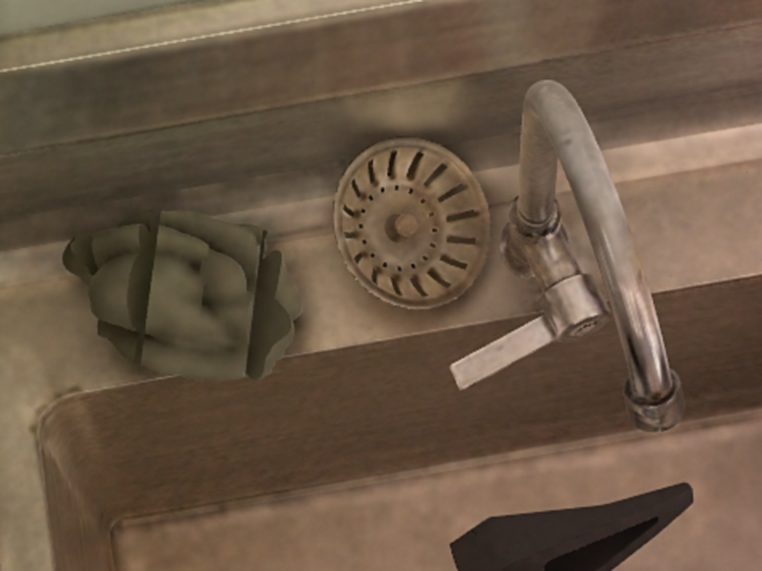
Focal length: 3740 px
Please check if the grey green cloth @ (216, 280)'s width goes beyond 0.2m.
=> no
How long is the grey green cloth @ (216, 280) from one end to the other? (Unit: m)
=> approx. 0.1m
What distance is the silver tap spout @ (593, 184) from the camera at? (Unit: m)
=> approx. 1.5m
